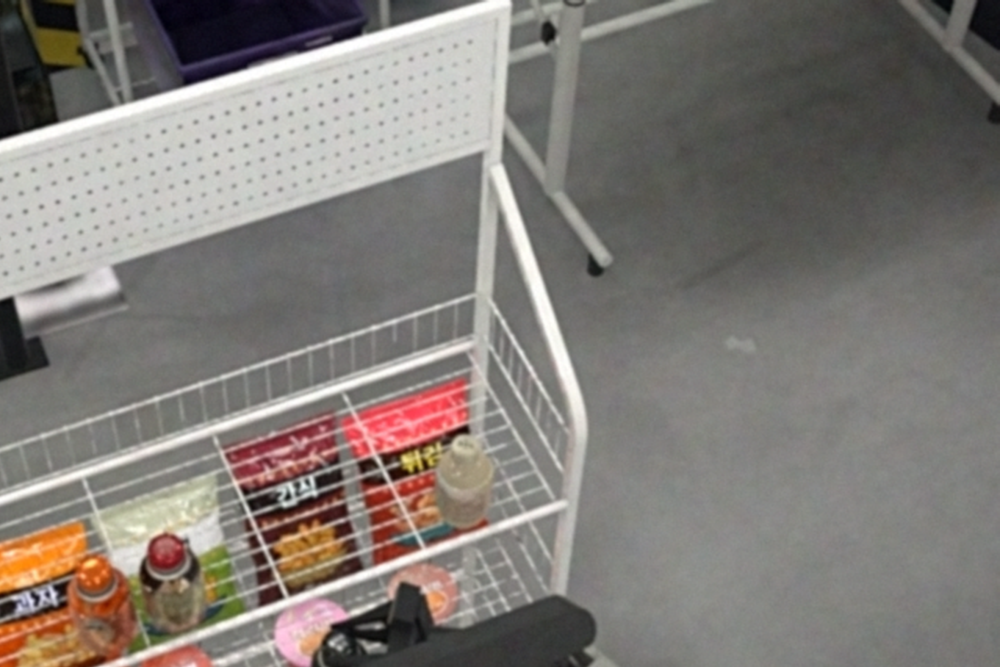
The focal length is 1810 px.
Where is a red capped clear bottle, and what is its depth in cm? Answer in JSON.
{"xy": [166, 609], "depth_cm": 190.3}
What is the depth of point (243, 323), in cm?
331.3
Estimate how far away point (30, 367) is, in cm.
323.3
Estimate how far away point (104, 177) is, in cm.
173.2
